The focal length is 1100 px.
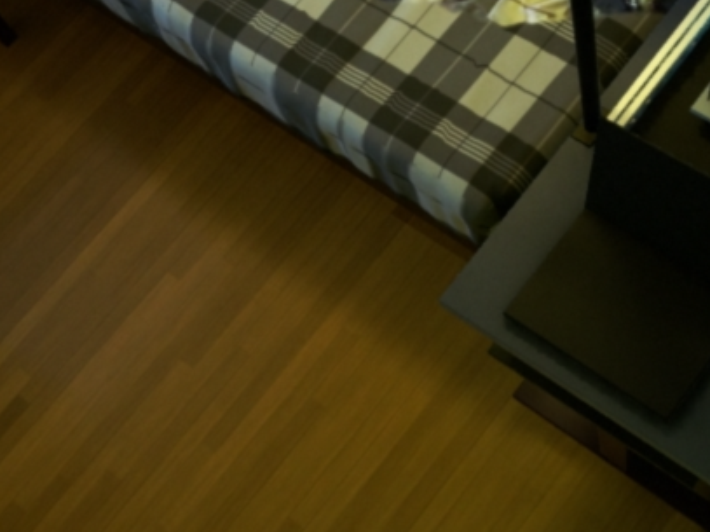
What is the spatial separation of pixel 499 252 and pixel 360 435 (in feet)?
3.329

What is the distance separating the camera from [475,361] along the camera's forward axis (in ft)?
9.735

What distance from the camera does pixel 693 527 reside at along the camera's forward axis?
263.8cm

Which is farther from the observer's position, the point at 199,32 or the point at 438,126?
the point at 199,32

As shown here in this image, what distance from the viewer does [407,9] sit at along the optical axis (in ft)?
8.990

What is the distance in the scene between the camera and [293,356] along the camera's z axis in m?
3.110

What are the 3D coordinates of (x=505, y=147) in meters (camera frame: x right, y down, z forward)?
(0.342, -0.270, 2.506)

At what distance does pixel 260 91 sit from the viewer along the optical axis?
288.8 cm

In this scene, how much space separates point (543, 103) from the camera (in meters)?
2.534

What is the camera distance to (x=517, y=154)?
98.08 inches

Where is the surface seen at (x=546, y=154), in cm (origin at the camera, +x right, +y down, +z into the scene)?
(43.7, -25.4, 249.7)

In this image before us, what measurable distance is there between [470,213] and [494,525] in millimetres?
823

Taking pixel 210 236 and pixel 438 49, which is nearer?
pixel 438 49

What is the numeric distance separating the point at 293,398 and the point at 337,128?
2.610 feet

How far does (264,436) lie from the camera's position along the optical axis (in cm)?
302.6

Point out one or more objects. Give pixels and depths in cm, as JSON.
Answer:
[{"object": "laptop", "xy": [658, 304], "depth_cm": 196.4}]

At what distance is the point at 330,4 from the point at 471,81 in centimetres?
45.0
